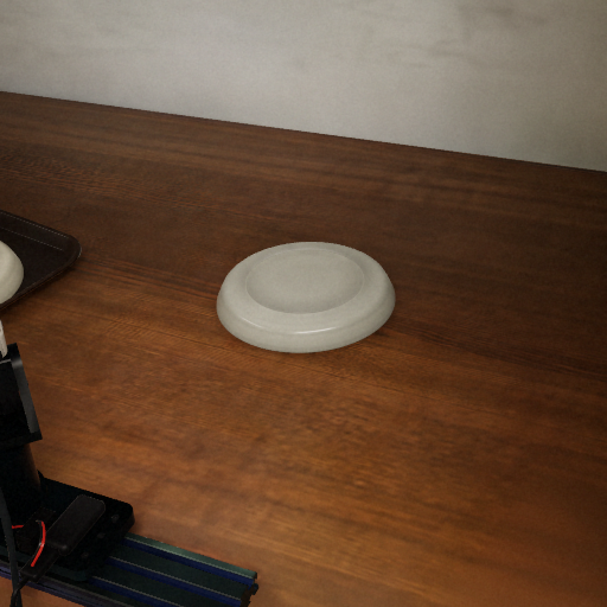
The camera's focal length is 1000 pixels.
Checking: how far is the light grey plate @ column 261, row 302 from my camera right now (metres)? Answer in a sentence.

Relative to the camera, the light grey plate @ column 261, row 302 sits at a depth of 0.989 m.

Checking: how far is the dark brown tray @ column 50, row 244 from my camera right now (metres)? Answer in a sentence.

Relative to the camera, the dark brown tray @ column 50, row 244 sits at a depth of 1.144 m.

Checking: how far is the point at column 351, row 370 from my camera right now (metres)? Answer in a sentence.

Relative to the camera, the point at column 351, row 370 sits at a depth of 0.927 m.

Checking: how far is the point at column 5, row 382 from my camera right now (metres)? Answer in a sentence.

Relative to the camera, the point at column 5, row 382 sits at a depth of 0.689 m.

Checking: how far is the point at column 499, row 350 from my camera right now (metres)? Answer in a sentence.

Relative to the camera, the point at column 499, row 350 sits at a depth of 0.941 m.

